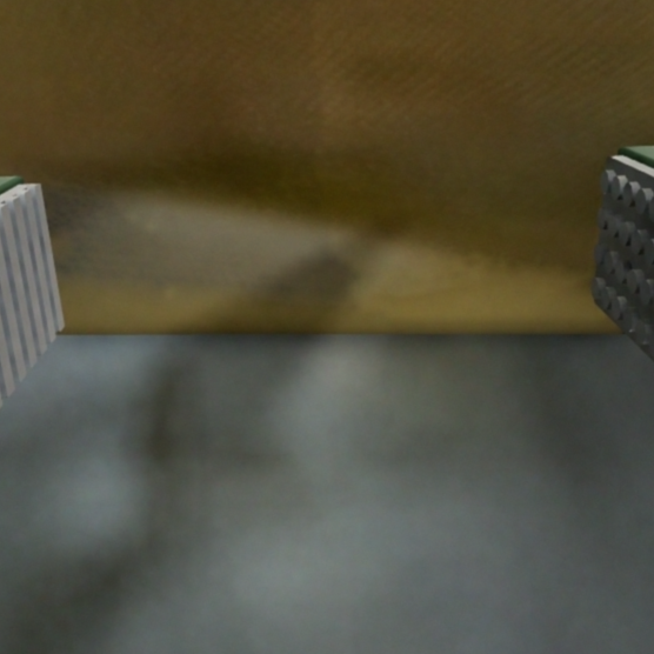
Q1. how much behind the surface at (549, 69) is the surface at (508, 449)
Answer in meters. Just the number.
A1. 0.047

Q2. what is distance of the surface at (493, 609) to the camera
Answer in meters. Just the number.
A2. 0.156

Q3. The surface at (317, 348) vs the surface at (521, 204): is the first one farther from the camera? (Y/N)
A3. Y.

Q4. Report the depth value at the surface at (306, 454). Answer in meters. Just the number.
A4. 0.175

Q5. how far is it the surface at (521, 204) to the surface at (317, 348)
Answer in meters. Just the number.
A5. 0.063

